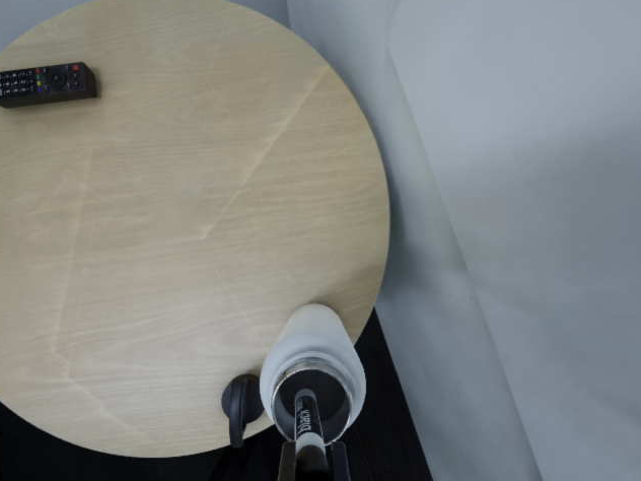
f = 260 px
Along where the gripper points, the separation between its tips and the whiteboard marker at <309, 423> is 3 cm.
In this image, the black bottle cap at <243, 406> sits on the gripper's left.
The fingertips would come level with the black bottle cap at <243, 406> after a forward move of 26 cm.
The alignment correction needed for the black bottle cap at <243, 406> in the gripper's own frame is 10 cm to the left and 11 cm down.
